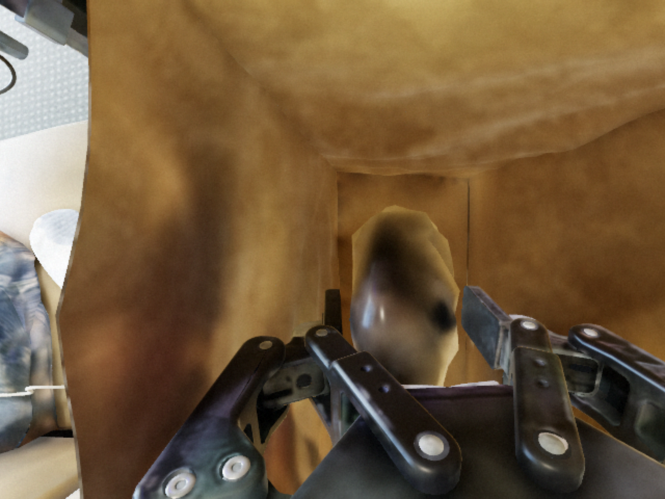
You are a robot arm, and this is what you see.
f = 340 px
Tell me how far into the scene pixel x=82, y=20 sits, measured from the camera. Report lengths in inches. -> Estimated at 19.7 in.
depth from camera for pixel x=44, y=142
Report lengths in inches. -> Estimated at 22.4 in.
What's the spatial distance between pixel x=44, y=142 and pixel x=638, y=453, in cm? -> Around 75.1 cm, point to point.
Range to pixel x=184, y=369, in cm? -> Approximately 9.6 cm.
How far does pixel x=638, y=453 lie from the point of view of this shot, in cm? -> It's roughly 7.0 cm from the lens.
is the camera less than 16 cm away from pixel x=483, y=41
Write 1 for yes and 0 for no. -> 1
